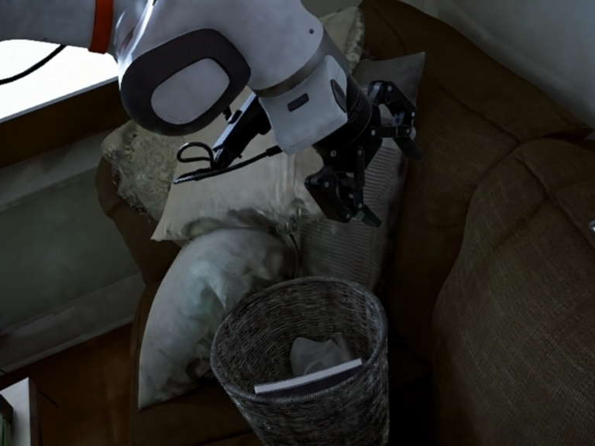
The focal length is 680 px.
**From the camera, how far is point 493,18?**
4.4 ft

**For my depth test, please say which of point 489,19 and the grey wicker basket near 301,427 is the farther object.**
point 489,19

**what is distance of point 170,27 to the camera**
1.8 ft

